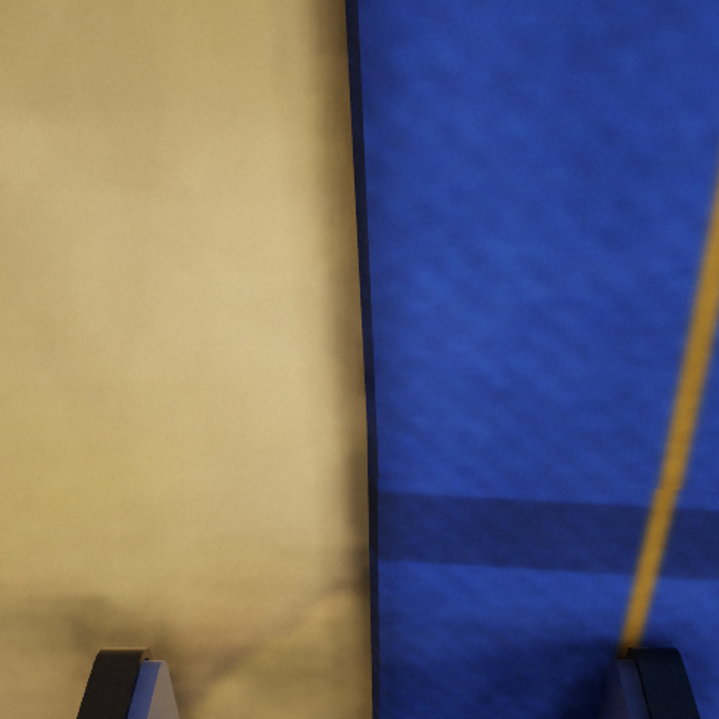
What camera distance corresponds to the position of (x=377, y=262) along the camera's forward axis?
0.078 metres

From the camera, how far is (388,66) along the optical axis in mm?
67

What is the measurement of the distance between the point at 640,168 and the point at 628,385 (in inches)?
0.85

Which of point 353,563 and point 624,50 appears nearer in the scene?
point 624,50

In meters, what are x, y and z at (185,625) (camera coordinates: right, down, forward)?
(-0.022, 0.033, 0.116)

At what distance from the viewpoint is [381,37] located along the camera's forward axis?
6.6cm

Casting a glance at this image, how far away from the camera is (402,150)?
0.071 meters

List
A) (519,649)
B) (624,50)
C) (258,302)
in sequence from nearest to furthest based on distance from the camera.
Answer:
1. (624,50)
2. (258,302)
3. (519,649)

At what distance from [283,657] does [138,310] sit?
2.15 inches

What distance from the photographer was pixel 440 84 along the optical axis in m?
0.068

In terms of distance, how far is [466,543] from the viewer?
0.320 feet

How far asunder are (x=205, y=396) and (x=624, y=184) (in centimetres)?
4.6

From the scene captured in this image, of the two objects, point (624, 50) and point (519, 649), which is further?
point (519, 649)

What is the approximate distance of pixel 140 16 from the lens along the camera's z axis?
7.1 cm

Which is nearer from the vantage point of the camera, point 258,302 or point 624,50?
point 624,50

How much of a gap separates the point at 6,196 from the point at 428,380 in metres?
0.041

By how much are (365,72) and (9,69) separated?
2.9 centimetres

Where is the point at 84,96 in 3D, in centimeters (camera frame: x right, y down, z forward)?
(-2.2, -2.2, 7.5)

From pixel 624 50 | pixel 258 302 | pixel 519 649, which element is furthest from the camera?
pixel 519 649

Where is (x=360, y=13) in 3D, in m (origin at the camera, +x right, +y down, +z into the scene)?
(0.000, -0.025, 0.065)

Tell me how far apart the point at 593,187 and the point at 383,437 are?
32 millimetres

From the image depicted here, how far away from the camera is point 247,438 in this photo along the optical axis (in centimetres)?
9.7

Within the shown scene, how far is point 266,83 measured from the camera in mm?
74
